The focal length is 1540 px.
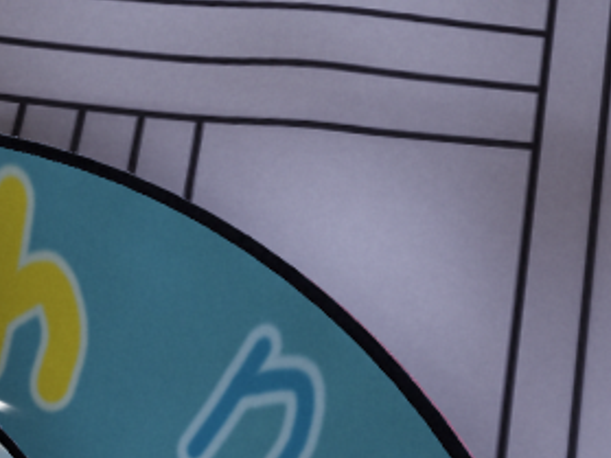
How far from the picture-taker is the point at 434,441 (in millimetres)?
181

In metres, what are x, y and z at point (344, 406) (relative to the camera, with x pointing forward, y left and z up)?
(0.188, -0.005, -0.022)

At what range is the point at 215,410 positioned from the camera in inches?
7.83

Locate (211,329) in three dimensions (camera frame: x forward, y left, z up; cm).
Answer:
(19.7, 1.2, -1.3)

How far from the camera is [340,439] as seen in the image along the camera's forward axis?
0.621 ft

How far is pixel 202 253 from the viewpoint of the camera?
195mm

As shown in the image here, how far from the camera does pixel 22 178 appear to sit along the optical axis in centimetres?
20.1

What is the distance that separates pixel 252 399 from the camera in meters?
0.196

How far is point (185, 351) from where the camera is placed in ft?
0.655

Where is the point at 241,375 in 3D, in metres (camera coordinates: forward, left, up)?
(0.196, 0.008, -0.019)

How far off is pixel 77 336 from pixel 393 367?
46mm

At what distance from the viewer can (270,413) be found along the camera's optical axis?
195 millimetres

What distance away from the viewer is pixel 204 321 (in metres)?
0.197

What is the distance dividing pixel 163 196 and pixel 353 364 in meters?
0.033
